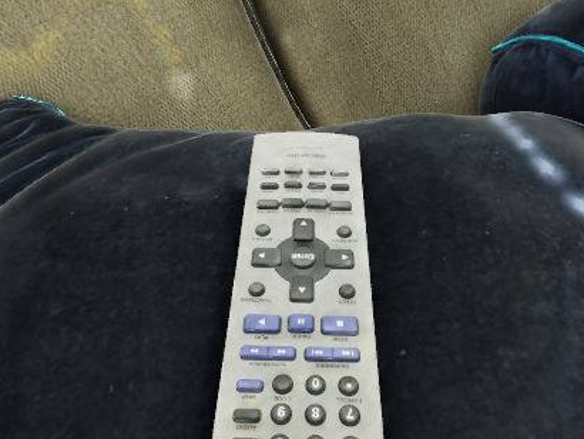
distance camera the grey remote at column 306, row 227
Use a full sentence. The camera is separated from the grey remote at column 306, row 227 by 20 centimeters.
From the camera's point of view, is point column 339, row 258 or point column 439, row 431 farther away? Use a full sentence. Between point column 439, row 431 and point column 339, row 258, the one lying at greater depth is point column 339, row 258.
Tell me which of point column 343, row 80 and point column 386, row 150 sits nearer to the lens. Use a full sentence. Of point column 343, row 80 and point column 386, row 150, the camera is closer to point column 386, row 150.
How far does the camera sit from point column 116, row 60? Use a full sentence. Looking through the camera, point column 116, row 60 is about 37 centimeters away.
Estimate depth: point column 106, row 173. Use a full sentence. Measured from the camera, point column 106, row 173 is 27 centimeters away.
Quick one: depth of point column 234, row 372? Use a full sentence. Point column 234, row 372 has a depth from the camera of 16 centimeters.
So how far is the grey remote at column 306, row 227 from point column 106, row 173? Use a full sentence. The distance of the grey remote at column 306, row 227 from point column 106, row 173 is about 13 centimeters.
